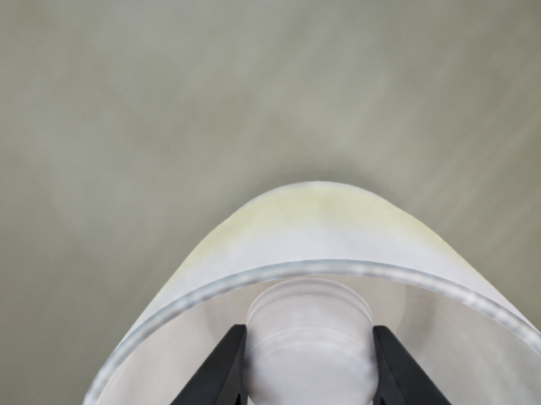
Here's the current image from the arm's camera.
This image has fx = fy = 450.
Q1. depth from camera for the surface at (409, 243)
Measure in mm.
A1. 78 mm.

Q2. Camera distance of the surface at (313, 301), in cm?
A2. 10 cm.

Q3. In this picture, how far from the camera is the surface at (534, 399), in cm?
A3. 9 cm.

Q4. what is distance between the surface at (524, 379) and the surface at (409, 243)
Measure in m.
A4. 0.05 m.

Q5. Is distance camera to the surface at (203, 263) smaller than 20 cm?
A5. Yes.

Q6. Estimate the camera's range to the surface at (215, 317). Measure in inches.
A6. 6 in.

